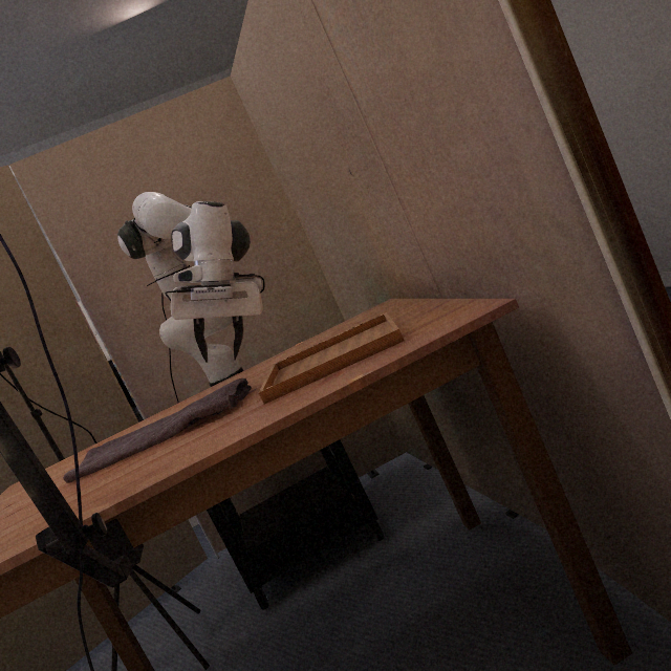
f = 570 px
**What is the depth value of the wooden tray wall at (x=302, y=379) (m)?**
1.06m.

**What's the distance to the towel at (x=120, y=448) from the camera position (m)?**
1.23m.

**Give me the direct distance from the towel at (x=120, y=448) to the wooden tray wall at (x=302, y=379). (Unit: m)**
0.47m.

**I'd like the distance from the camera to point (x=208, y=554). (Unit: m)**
2.42m.

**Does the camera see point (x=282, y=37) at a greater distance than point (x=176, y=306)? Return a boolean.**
True

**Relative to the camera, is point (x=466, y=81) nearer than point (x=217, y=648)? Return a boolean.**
True

